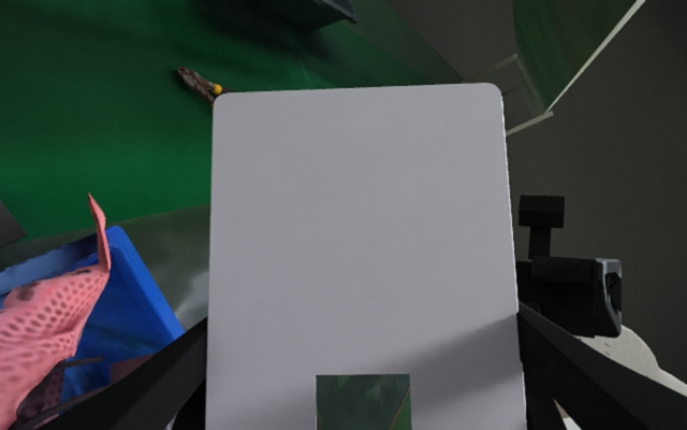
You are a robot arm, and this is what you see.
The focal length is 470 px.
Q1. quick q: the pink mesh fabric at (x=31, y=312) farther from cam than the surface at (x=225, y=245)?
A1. yep

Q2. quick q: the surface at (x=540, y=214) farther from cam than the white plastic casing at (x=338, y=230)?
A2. yep

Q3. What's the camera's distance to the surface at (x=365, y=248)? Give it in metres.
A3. 0.103 metres

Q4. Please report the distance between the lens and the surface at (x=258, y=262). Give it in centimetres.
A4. 10.3 centimetres

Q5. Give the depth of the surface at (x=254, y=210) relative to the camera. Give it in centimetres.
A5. 10.5 centimetres

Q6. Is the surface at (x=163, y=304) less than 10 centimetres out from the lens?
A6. nope

